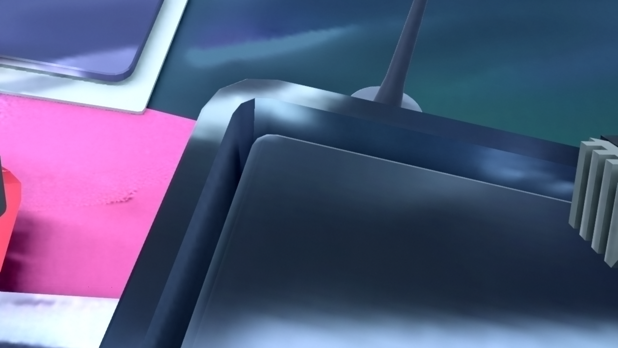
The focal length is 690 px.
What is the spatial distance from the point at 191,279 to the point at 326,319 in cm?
4.3

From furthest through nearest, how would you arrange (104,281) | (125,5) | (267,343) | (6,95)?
(125,5) > (6,95) > (104,281) > (267,343)

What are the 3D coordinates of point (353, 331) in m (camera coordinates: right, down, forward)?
(0.010, 0.037, 0.161)

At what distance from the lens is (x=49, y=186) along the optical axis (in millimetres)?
341

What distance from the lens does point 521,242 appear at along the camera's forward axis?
18.1 cm

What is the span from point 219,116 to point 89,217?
166mm

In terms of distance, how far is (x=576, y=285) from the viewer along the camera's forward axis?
175mm

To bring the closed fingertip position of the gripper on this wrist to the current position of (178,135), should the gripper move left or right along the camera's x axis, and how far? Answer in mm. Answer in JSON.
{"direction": "left", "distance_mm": 68}

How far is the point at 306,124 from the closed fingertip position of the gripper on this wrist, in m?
0.109

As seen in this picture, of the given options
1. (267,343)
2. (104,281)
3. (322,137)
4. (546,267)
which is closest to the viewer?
(267,343)

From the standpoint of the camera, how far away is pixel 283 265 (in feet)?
0.558

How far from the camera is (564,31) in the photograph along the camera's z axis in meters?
0.458

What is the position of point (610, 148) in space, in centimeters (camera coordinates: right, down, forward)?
(4.0, -0.3, 9.0)

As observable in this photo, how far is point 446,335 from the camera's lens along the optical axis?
163 mm

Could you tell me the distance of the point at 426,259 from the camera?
0.175 metres

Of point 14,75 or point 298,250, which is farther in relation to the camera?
point 14,75

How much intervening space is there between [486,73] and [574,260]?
26.2 centimetres

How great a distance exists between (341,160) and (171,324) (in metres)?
0.063

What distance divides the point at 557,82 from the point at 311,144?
0.282m

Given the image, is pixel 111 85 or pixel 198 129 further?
pixel 111 85

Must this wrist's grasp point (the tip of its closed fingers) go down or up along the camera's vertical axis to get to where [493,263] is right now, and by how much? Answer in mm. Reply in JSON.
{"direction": "down", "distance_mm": 23}

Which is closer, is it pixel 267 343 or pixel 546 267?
pixel 267 343

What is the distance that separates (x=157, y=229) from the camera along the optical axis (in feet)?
0.552

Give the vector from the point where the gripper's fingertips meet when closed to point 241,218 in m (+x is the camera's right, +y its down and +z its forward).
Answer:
(-0.015, 0.011, 0.081)

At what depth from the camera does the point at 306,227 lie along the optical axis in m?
0.178

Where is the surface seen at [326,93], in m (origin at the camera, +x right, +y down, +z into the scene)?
(0.005, -0.024, 0.203)

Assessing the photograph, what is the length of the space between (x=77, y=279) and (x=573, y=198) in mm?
262
